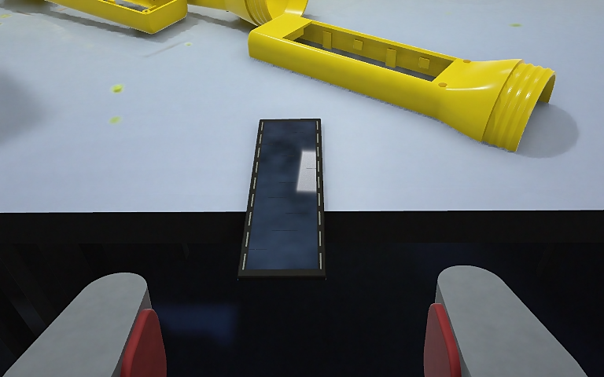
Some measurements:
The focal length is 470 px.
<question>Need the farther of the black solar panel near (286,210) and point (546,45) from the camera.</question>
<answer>Point (546,45)</answer>
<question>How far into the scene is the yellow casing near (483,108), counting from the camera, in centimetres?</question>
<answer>20.8cm</answer>
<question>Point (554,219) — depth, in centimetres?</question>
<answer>18.3cm</answer>
